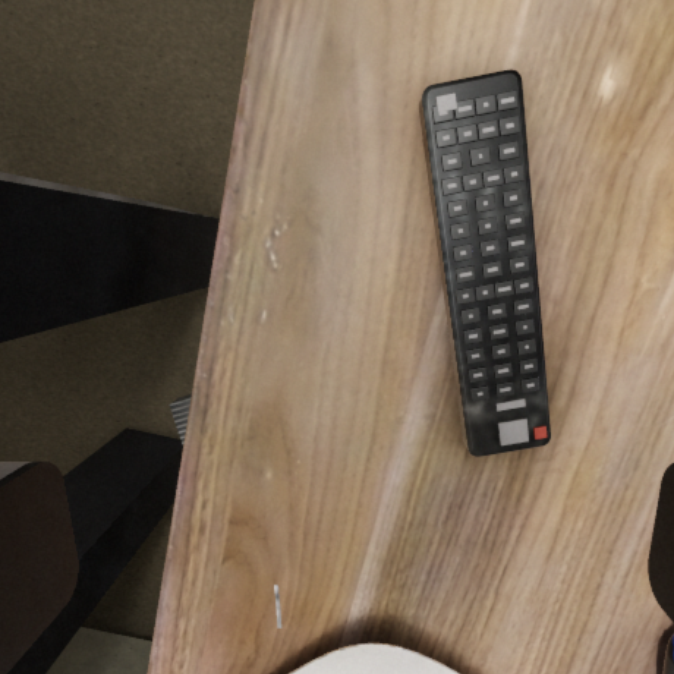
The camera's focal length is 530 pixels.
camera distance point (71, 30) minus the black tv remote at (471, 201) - 87.5 cm.
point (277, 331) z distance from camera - 26.3 cm.
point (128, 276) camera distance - 75.1 cm.
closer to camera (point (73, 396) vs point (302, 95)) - Point (302, 95).
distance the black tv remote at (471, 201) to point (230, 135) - 98.2 cm.
